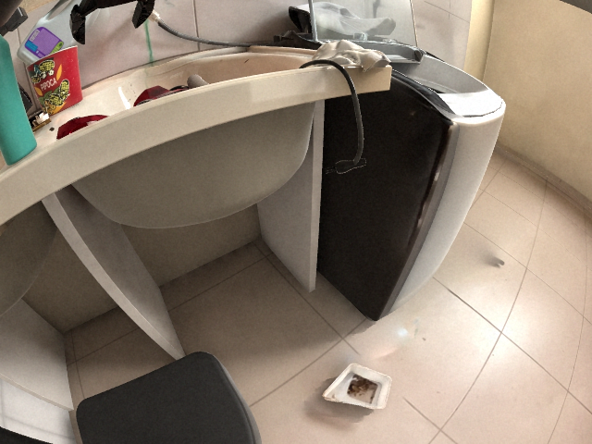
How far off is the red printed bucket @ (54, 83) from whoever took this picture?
Approximately 38.7 centimetres.

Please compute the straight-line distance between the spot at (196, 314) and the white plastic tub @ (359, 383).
Just about 74.4 centimetres.

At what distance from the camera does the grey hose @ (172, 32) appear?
Estimated at 58.3 centimetres.

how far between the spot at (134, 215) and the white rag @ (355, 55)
About 49.7 centimetres.

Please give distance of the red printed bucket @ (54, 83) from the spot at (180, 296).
About 102.5 centimetres.

